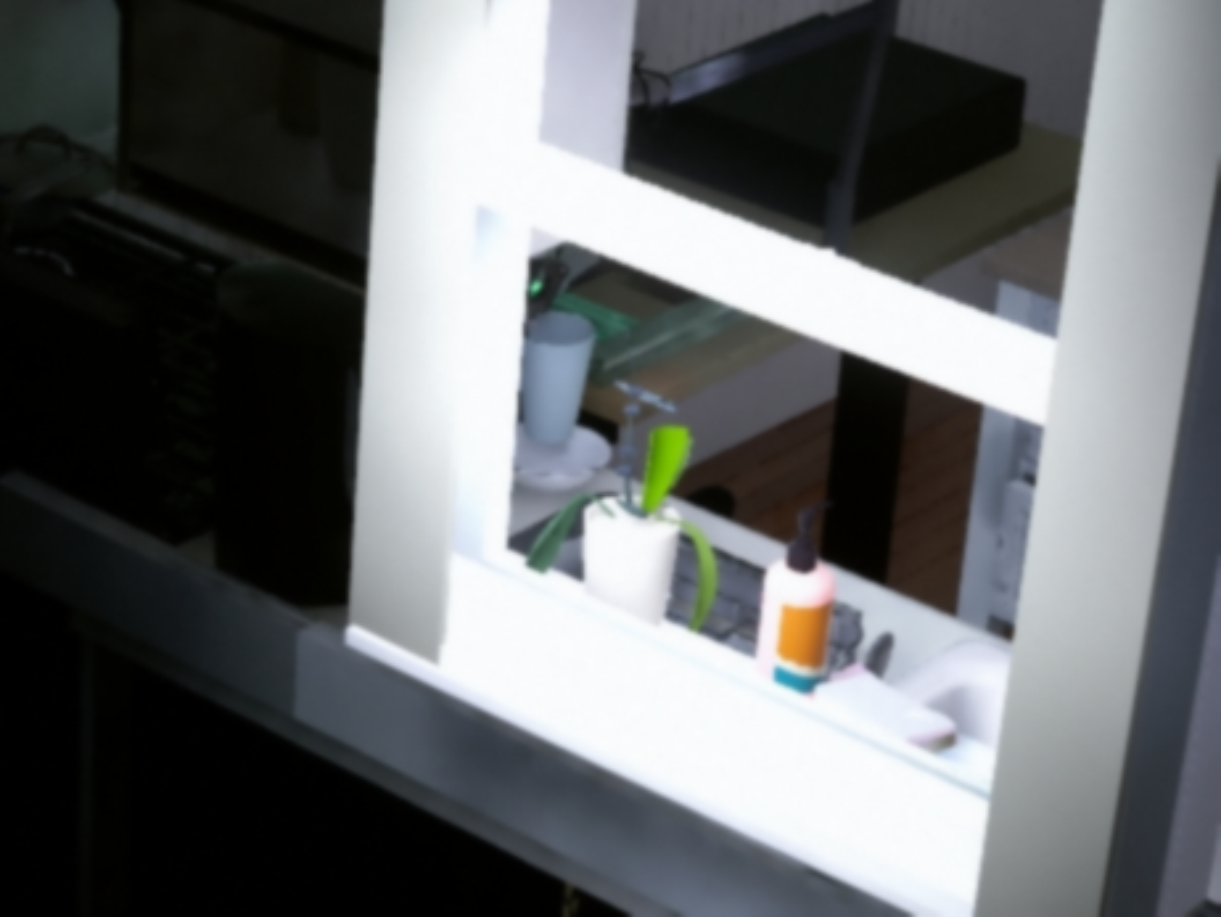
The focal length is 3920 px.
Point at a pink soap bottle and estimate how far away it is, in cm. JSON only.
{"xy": [799, 667], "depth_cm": 340.0}
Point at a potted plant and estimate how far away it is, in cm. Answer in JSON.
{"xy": [643, 566], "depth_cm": 347.0}
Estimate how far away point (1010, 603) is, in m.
5.134
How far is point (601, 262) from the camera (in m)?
4.945
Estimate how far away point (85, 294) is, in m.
4.076
